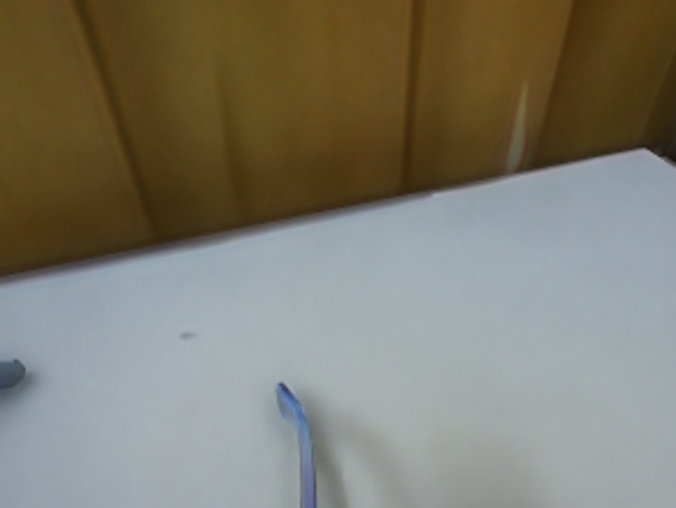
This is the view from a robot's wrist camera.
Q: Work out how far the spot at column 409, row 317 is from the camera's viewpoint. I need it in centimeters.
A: 18.0 centimeters
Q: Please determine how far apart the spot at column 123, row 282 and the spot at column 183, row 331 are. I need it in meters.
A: 0.038 meters
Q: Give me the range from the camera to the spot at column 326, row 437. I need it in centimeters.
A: 14.8 centimeters
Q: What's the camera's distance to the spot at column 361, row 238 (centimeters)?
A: 21.5 centimeters
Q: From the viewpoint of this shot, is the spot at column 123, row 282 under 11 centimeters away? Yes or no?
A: no
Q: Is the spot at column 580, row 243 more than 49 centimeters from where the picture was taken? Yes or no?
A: no
